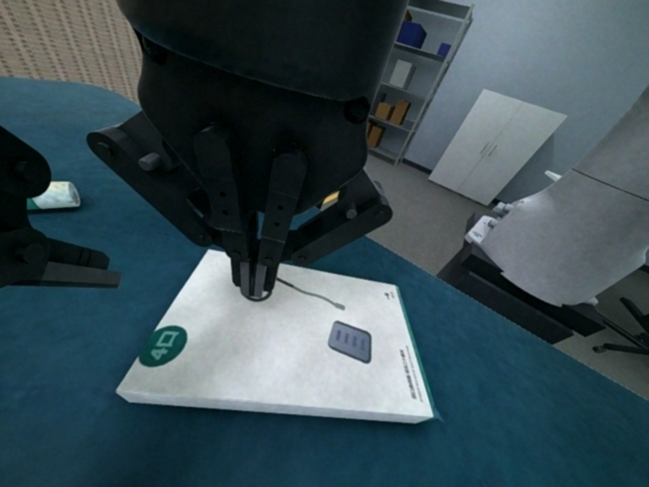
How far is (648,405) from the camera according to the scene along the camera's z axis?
21.9 centimetres

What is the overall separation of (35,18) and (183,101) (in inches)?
46.05

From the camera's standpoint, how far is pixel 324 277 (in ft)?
0.66

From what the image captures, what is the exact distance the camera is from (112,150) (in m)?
0.08

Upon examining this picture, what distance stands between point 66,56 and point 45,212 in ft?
3.25

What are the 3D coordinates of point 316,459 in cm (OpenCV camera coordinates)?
(-0.5, 12.9, 12.4)

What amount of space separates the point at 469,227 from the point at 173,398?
0.50 m

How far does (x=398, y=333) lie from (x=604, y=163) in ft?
0.97

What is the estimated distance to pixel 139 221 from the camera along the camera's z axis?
22.0 cm

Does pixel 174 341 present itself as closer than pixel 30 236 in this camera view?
No

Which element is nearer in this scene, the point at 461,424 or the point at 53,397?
the point at 53,397

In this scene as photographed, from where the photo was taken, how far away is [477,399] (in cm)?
17.5

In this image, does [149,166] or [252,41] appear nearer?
[252,41]

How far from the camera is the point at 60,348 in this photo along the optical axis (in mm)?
130

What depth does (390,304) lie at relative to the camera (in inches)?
7.74

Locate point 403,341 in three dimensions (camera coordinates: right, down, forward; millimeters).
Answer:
(65, 81, 171)

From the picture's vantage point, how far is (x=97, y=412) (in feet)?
0.38
